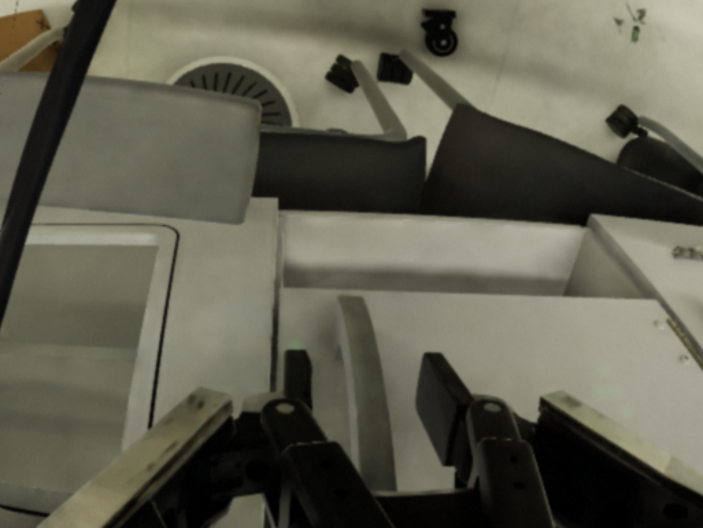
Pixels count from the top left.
Looking through the camera, the spot at (x=648, y=111) is about 33.9 inches away.
In this image, the depth of the spot at (x=241, y=465) is roughly 4.4 inches.
The depth of the caster near (x=441, y=41) is 29.4 inches.
Looking at the spot at (x=156, y=302) and the spot at (x=381, y=203), what sits nearer the lens is the spot at (x=156, y=302).
The spot at (x=377, y=410) lies at roughly 6.5 inches from the camera.
In the comparison between the spot at (x=325, y=158) and the spot at (x=484, y=44), the closer to the camera is the spot at (x=325, y=158).
Taking depth into account, the caster near (x=441, y=41) and the spot at (x=377, y=410) are 28.2 inches apart.
